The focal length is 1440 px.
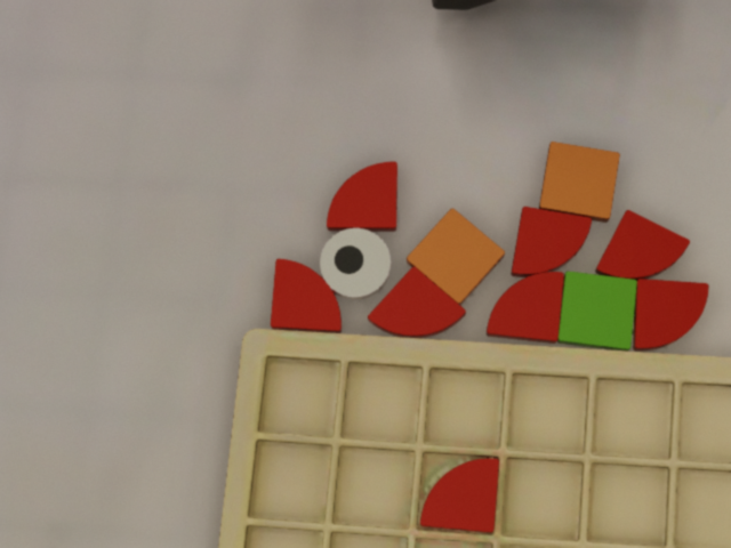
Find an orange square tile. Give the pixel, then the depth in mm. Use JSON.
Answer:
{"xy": [567, 166], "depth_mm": 505}

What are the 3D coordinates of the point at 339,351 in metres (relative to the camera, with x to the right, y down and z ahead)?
(-0.009, 0.026, 0.492)

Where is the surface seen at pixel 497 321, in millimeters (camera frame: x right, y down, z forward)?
(45, 16, 493)

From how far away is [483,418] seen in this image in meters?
0.487

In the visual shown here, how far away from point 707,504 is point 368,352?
12.4cm

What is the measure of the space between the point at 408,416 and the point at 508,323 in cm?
4.7

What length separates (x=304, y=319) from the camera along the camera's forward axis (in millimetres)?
496

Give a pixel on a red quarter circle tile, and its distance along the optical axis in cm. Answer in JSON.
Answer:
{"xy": [533, 254], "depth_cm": 49.8}

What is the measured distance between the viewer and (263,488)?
1.591 ft

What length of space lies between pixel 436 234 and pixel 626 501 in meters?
0.111

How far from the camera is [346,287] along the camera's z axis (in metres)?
0.498

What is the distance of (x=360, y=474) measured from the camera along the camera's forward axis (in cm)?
48.5

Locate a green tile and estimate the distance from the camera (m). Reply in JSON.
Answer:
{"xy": [609, 313], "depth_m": 0.492}

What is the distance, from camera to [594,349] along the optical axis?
48.9cm

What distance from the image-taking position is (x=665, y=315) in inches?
19.33

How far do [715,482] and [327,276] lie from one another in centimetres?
14.8

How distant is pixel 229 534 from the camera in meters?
0.479
